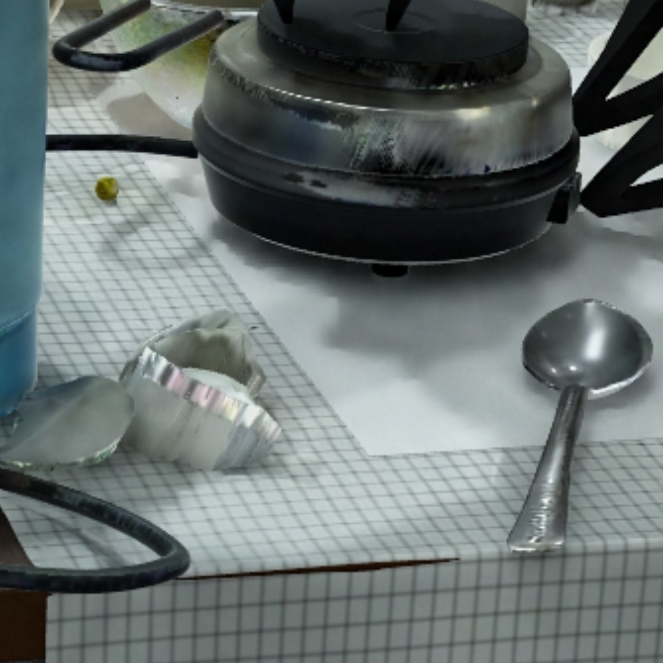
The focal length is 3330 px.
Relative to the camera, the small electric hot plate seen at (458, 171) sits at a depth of 44.8 inches.
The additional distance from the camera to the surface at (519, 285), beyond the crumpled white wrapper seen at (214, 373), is 6.0 inches.
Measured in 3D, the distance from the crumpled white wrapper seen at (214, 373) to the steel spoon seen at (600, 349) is 5.9 inches.
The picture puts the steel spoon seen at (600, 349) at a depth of 43.2 inches.
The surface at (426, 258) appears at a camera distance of 45.3 inches.
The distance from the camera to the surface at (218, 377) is 39.8 inches.
